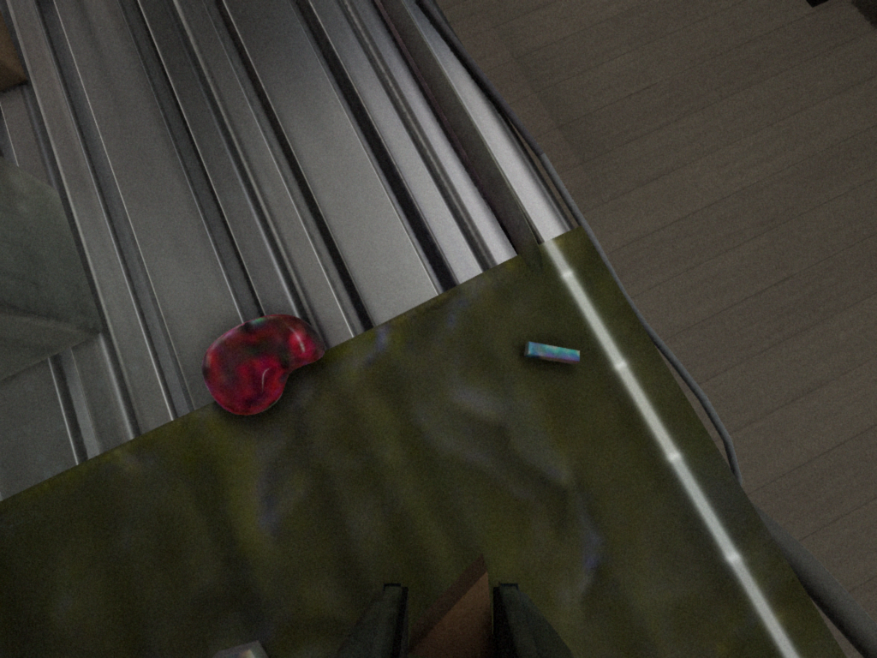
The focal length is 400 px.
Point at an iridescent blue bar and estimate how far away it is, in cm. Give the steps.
Pixel: (535, 349)
Edge pixels: (525, 348), (579, 357)
Apparent size = √((579 − 525)² + (357 − 348)²) = 55 px
True size ≈ 2.1 cm
Depth = focal length × true size / apparent size = 400 × 2.1 / 55 = 15.3 cm
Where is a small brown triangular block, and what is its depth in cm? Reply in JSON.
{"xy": [438, 628], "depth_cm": 9.4}
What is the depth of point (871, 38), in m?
1.071
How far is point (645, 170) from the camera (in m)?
1.007
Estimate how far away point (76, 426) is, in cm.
17.0
